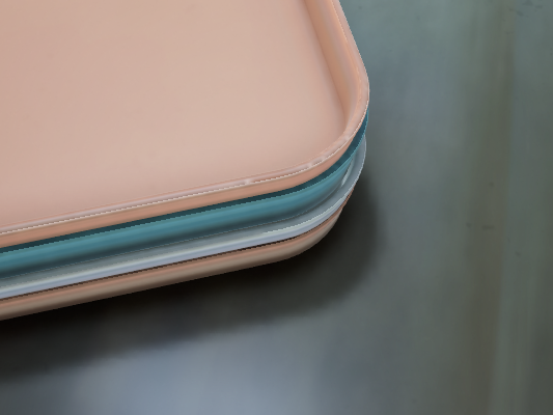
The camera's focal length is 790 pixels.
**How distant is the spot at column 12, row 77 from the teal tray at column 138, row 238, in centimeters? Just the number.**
6.6

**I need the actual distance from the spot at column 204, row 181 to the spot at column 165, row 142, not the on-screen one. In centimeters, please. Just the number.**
1.7

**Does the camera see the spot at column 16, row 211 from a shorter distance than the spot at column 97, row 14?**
Yes.

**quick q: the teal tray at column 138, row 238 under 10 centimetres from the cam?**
No.

